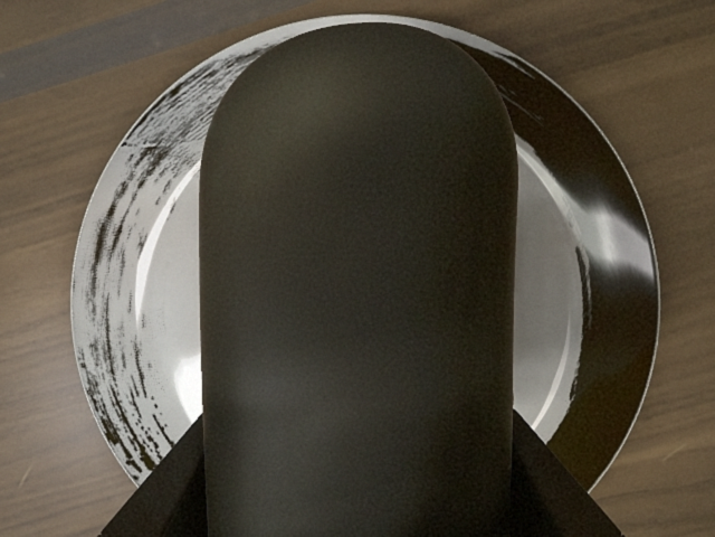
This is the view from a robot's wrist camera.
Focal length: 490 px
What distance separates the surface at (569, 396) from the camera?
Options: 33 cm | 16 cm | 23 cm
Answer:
23 cm
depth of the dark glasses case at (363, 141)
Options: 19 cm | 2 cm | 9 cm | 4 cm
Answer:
9 cm
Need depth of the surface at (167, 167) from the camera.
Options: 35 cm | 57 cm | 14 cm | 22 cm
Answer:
22 cm
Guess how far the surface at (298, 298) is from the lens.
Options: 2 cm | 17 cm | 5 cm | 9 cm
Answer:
9 cm
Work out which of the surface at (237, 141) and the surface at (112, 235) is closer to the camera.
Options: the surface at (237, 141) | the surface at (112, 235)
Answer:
the surface at (237, 141)
